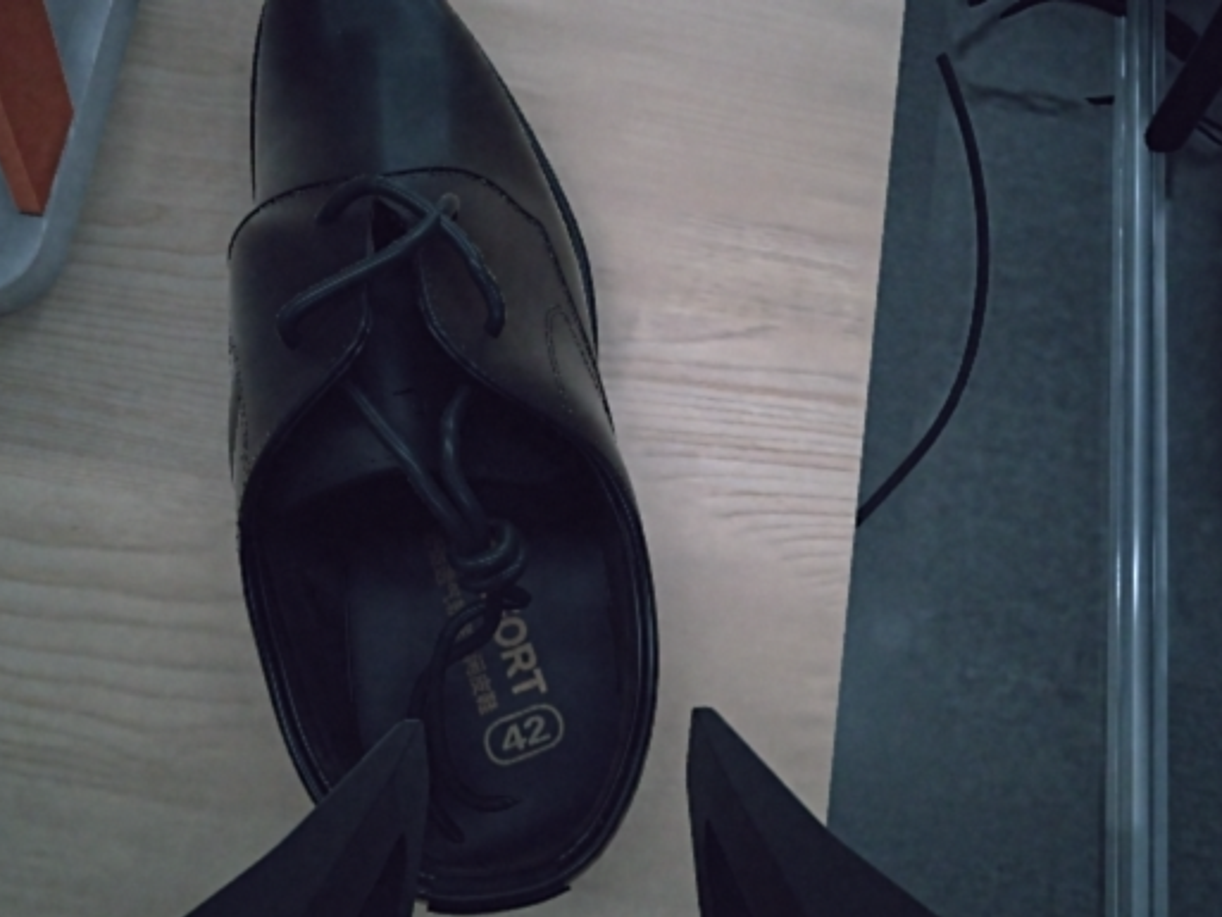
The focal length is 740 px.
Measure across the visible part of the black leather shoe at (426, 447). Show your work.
Actual size ≈ 7.8 cm
Endpoints: (233, 487), (609, 411)
Size in the image = √((609 − 233)² + (487 − 411)²) = 384 px
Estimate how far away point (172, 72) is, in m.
0.254
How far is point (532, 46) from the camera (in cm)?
26.9
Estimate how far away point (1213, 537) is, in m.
1.031
